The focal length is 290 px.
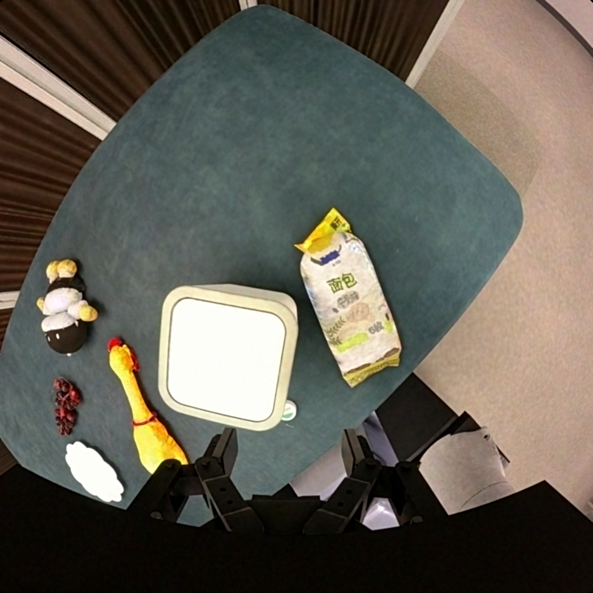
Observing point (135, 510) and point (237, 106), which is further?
point (237, 106)

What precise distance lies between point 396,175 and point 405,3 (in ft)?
1.66

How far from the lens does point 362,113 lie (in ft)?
1.30

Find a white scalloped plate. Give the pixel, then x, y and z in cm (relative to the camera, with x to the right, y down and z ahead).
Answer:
[90,470], at (-48.8, 41.1, 46.8)

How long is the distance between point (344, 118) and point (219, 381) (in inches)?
16.55

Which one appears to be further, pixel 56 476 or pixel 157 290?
pixel 56 476

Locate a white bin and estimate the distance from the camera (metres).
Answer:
(242, 361), 0.269 metres

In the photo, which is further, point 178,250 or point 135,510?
point 178,250

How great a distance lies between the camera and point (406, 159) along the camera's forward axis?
400mm

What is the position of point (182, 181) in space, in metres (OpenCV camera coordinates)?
(-0.183, -0.185, 0.414)

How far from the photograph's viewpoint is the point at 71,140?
44.1 cm

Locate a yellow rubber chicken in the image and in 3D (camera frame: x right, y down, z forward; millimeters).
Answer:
(154, 444), at (-239, 250, 399)

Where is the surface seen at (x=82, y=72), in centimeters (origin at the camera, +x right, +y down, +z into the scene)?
(-41.3, -43.2, 32.3)

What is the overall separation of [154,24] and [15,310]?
0.71 metres

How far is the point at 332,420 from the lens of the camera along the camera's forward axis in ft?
1.44

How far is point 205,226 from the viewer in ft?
1.37

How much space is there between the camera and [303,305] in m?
0.42

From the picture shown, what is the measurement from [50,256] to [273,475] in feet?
2.01

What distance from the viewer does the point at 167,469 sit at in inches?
4.67

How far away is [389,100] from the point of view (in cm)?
39.2
